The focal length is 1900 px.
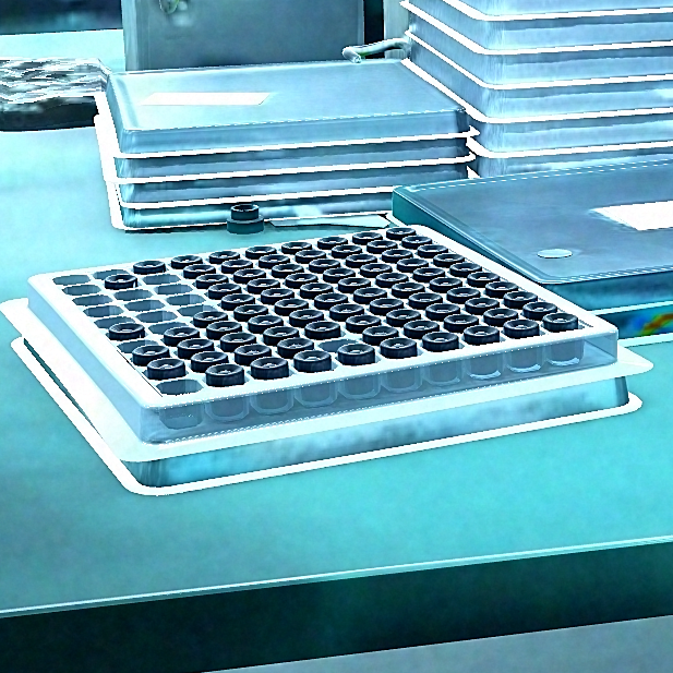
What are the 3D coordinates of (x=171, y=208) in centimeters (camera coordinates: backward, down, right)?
(-105.9, -7.1, -9.1)

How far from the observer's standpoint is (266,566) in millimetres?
635

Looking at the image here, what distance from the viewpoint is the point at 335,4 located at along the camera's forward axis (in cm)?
133.9

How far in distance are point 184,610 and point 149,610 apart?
1.1 centimetres

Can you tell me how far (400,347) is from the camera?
735mm

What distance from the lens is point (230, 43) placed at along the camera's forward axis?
1.334 metres

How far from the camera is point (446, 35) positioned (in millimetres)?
1133

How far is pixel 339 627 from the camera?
62.9cm

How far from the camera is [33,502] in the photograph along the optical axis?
0.695 m

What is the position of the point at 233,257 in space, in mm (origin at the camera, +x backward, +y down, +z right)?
(-871, -36, -47)

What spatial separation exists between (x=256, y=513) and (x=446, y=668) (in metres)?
1.511

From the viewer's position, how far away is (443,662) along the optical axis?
7.092 feet

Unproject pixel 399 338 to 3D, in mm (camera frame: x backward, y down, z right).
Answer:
(-746, 1, 25)

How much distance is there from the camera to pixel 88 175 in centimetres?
120.3

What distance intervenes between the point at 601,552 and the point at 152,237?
47.1 cm

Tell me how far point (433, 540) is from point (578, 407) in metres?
0.131
